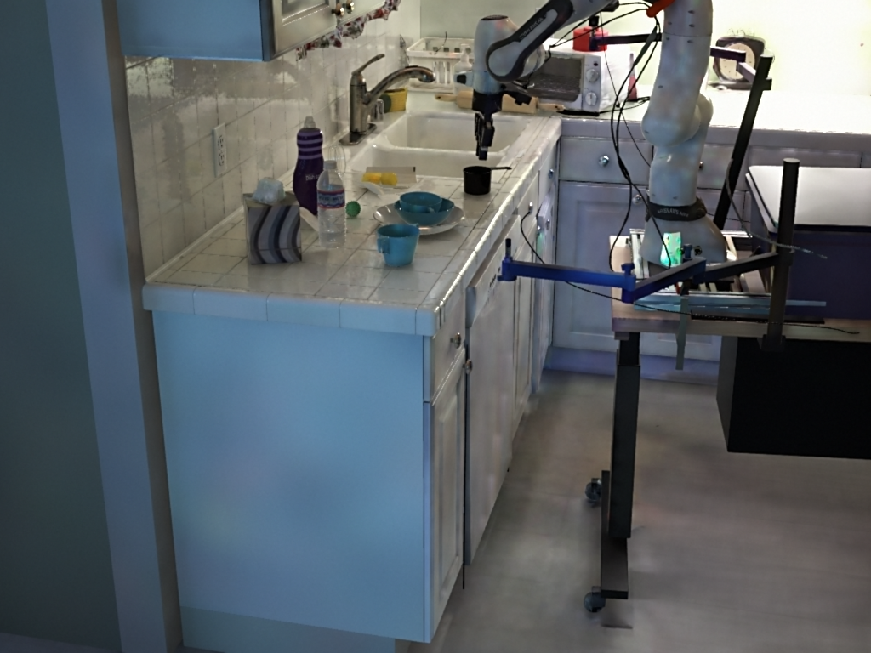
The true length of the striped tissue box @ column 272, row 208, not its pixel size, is 19 centimeters.
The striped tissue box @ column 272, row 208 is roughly 12 centimeters across.
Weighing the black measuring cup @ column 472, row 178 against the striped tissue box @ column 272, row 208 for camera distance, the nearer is the striped tissue box.
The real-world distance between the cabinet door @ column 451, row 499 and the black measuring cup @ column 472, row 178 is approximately 85 centimeters.
